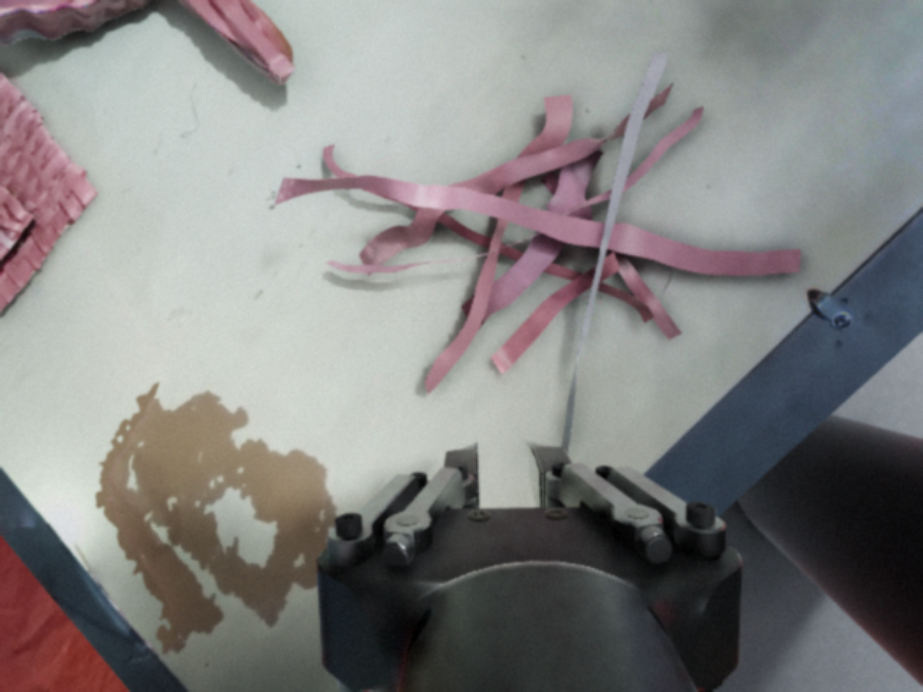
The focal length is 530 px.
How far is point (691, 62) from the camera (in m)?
0.27
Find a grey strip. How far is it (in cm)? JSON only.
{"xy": [630, 139], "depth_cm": 24.7}
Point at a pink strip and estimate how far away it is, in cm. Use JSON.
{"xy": [579, 147], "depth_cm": 27.0}
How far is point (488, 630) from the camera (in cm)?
7.6
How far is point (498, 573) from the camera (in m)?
0.09
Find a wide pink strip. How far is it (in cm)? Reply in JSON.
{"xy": [508, 281], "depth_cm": 28.0}
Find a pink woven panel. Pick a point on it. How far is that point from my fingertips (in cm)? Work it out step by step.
Where the fingertips would meet: pixel (501, 446), depth ≈ 23.4 cm
Pink woven panel: pixel (244, 30), depth ≈ 28.5 cm
Ahead = object depth − fingertip depth = 28.5 − 23.4 = 5.1 cm
Right of the fingertips ≈ -13.3 cm
Down from the fingertips ≈ -21.3 cm
Straight-line distance = √(ahead² + right² + down²) = √(5.1² + (-13.3)² + (-21.3)²) = 25.6 cm
